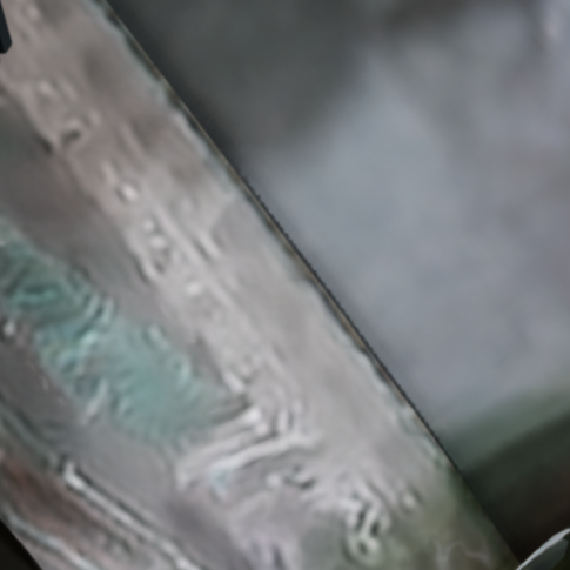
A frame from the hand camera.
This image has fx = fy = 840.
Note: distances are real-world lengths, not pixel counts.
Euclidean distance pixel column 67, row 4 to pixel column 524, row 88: 100 mm
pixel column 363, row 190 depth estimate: 188 mm
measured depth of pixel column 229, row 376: 193 mm
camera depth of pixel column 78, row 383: 196 mm
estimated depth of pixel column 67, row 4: 176 mm
